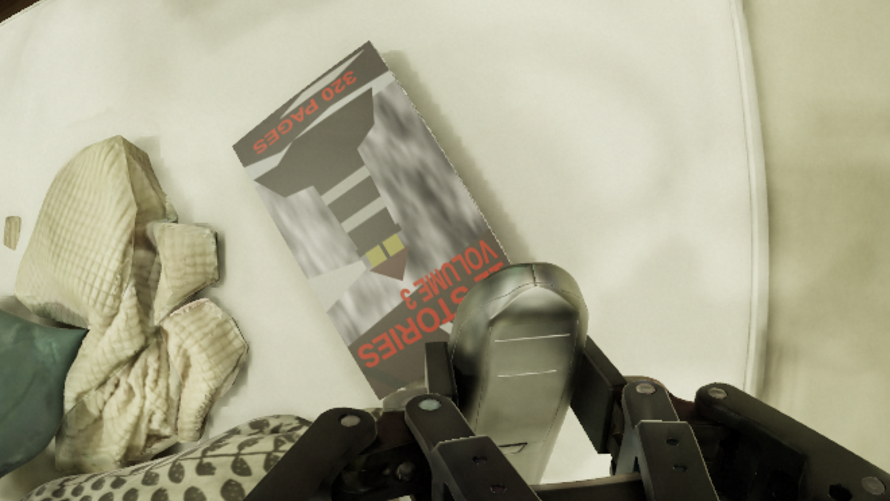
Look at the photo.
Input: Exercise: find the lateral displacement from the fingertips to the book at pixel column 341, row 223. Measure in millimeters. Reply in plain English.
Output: About 65 mm left, I think.
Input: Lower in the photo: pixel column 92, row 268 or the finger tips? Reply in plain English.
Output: The finger tips are lower in the photo.
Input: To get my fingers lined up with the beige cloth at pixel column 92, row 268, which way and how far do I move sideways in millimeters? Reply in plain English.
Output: Maybe 231 mm left.
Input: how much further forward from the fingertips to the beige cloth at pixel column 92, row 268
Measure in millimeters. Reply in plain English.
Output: Around 147 mm to go.
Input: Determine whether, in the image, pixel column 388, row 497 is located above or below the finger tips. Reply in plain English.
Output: Pixel column 388, row 497 appears below the finger tips in the image.
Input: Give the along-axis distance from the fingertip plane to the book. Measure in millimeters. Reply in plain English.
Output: 136 mm in the pointing direction.
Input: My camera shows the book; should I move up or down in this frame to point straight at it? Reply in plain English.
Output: Shift up.
